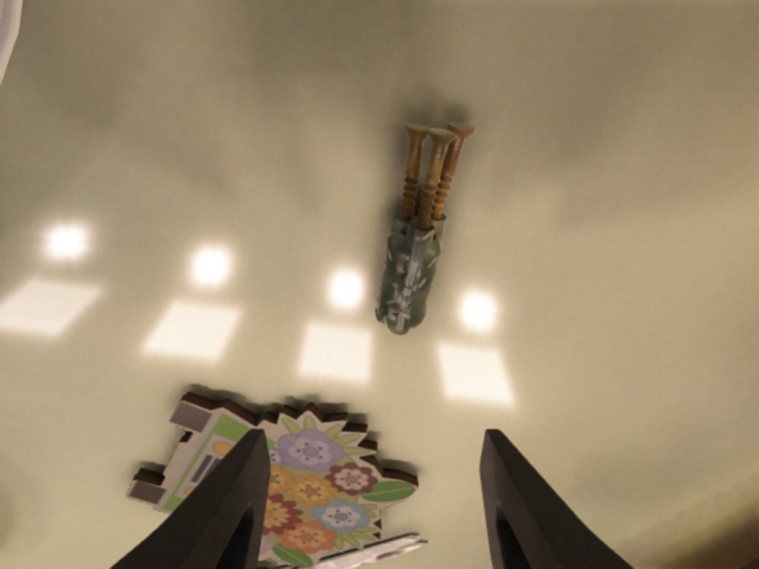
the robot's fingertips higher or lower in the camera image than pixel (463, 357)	lower
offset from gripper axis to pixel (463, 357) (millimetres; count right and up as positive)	32, -24
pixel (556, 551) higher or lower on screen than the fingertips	lower
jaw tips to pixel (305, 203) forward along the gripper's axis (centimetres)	6.0
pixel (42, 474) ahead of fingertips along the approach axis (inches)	2.4
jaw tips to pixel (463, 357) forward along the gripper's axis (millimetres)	60
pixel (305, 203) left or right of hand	left
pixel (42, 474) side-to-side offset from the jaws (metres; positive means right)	-0.151
